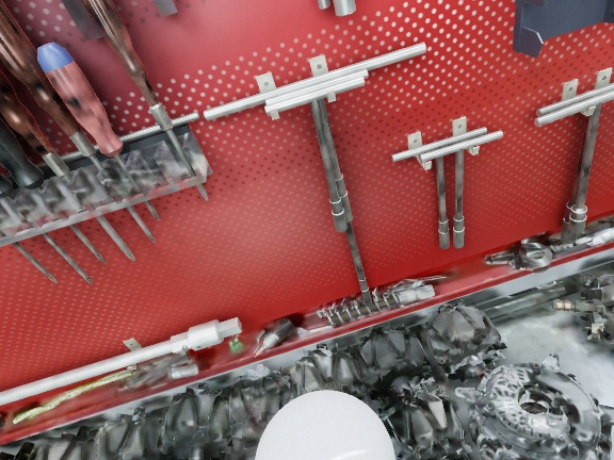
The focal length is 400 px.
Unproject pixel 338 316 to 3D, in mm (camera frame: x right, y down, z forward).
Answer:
(40, 109, 494)

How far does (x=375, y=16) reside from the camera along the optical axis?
293 mm

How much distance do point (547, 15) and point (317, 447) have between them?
0.392 metres

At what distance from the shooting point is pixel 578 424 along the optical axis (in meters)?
0.369

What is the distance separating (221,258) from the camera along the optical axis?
0.413 metres

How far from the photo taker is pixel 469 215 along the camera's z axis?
0.435 metres

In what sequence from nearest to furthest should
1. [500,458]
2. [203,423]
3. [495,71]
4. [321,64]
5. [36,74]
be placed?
[36,74] < [321,64] < [495,71] < [500,458] < [203,423]

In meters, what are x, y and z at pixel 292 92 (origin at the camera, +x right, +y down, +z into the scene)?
(-0.010, -0.103, 0.297)

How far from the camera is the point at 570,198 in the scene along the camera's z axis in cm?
44.6

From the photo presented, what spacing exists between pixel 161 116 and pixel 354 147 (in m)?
0.163

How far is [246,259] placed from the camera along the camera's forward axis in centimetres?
42.0

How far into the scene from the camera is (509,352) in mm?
536

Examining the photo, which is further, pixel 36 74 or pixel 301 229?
pixel 301 229

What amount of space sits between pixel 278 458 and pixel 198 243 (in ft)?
0.674

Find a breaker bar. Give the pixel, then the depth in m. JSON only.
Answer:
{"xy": [210, 333], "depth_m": 0.443}

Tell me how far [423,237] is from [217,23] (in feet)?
0.978

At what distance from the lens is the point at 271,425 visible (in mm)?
351

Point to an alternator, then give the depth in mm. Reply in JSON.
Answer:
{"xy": [546, 439], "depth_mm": 355}

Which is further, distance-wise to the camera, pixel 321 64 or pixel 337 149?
pixel 337 149
